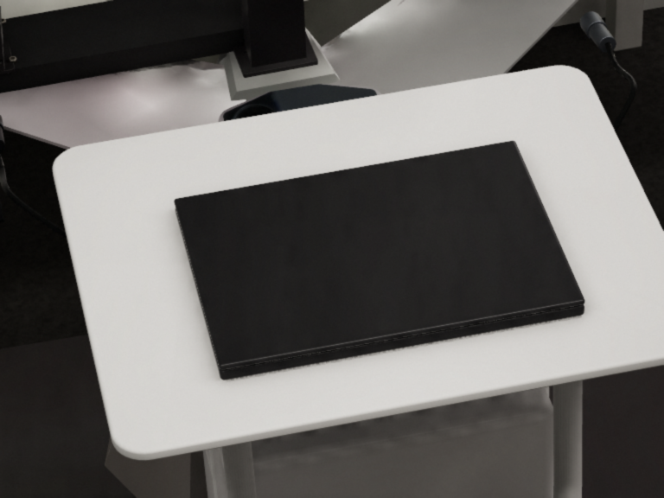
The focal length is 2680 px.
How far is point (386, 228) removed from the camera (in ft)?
7.819

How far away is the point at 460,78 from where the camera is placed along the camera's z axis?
106.50 inches

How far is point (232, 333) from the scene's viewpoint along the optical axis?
228.8cm

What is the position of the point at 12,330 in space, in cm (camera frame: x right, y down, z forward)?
(-42.1, 10.8, 353.4)

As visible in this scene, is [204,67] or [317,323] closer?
[317,323]

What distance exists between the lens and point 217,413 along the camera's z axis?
224.3 cm

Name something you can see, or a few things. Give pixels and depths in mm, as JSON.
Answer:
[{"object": "laptop computer", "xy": [382, 271], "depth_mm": 2339}]

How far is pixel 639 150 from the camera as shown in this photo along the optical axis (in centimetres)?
377.6

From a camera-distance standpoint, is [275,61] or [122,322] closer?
[122,322]

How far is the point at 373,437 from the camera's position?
2400mm

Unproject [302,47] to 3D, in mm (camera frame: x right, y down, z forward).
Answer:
(-30, -203, 2710)

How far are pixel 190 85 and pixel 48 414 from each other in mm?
818

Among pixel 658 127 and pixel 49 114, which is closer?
pixel 49 114

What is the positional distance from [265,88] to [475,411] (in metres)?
0.458

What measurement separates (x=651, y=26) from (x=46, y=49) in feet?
4.928

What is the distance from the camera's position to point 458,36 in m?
2.753

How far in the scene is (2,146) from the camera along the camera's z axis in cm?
259.3

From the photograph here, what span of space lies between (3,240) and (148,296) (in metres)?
1.348
